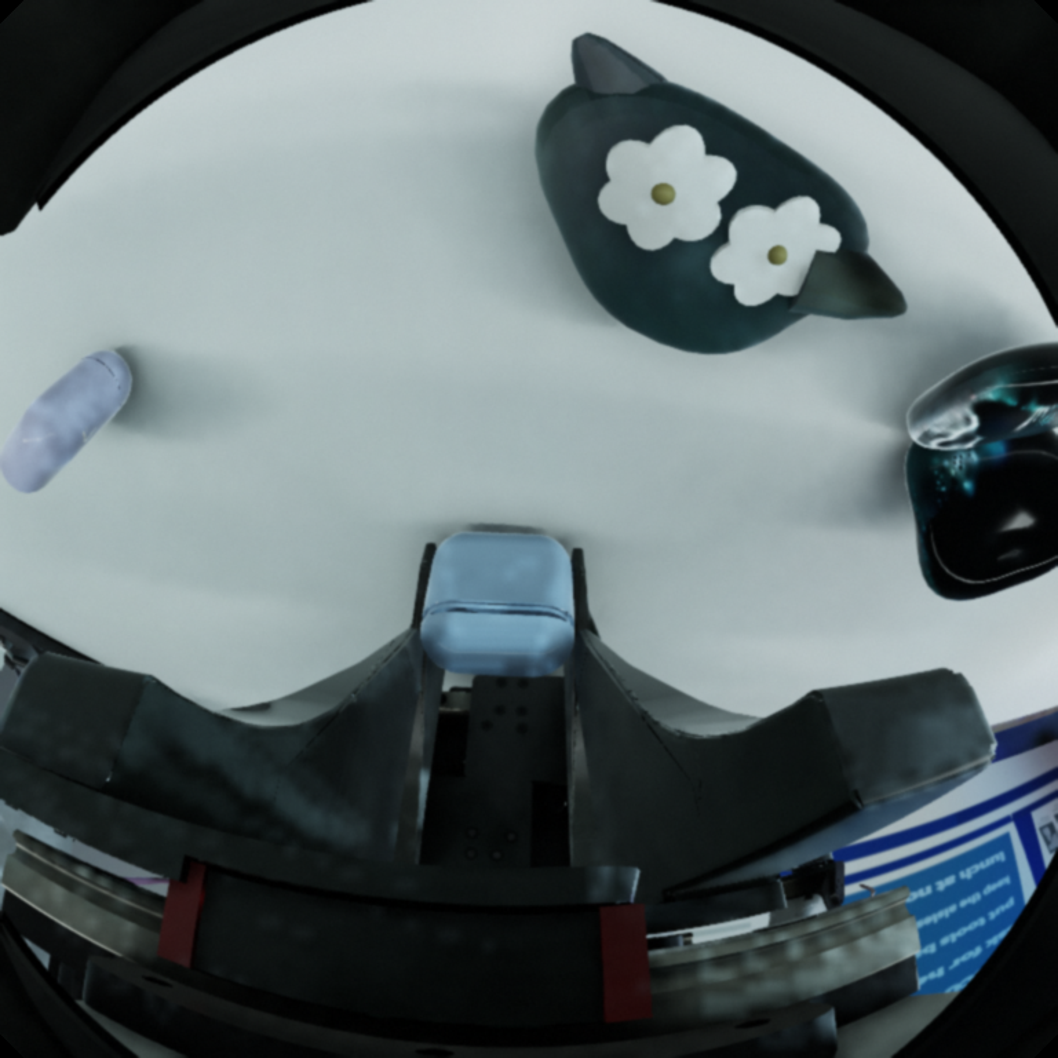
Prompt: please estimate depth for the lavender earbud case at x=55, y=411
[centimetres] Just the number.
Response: 9

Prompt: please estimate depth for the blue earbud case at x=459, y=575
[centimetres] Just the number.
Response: 15

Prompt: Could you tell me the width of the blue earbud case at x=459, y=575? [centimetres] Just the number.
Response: 4

